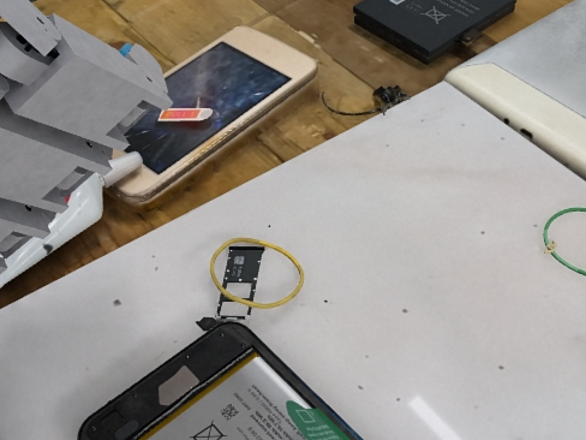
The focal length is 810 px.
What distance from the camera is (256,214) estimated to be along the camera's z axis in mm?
384

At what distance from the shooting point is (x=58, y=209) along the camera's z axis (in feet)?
0.993

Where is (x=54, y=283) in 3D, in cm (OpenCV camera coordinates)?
(-10.4, 2.7, 36.6)

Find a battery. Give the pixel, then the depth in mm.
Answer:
[442,13], 486 mm

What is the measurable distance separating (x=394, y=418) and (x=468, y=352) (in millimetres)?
42

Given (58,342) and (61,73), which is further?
(58,342)

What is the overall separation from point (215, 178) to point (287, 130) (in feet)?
0.166

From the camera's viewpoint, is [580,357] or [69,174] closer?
[69,174]

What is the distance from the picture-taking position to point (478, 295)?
0.340m

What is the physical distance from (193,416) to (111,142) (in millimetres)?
105

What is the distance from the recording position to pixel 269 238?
0.373 meters

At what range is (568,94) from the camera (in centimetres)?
42.7

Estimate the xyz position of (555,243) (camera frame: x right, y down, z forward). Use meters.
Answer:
(0.117, 0.010, 0.353)

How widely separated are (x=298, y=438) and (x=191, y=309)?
0.267 feet

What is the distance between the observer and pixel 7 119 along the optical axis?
0.847ft

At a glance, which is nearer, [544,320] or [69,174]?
[69,174]

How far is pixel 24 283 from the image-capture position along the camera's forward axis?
15.07 inches

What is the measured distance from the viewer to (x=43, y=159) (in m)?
0.274
